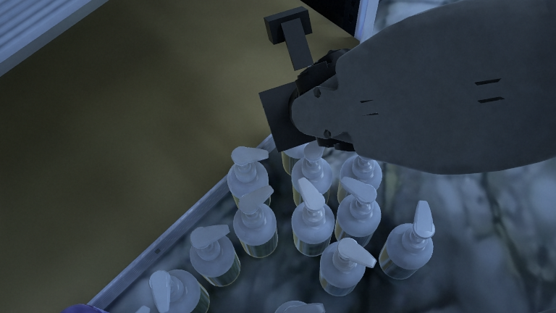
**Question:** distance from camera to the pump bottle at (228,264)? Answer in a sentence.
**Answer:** The pump bottle at (228,264) appears at a camera distance of 55.0 cm.

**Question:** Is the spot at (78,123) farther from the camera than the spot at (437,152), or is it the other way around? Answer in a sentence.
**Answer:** In this photo, of the spot at (78,123) and the spot at (437,152), the more distant one is the spot at (78,123).

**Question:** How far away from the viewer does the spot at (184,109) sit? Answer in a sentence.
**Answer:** The spot at (184,109) is at a depth of 69.0 cm.

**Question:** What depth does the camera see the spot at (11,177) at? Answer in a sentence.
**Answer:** The depth of the spot at (11,177) is 65.2 cm.

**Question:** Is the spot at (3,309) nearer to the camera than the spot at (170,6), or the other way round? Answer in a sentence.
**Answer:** Checking the spot at (170,6) against the spot at (3,309), the one with less depth is the spot at (3,309).

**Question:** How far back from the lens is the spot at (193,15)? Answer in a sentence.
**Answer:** The distance between the lens and the spot at (193,15) is 77.1 cm.

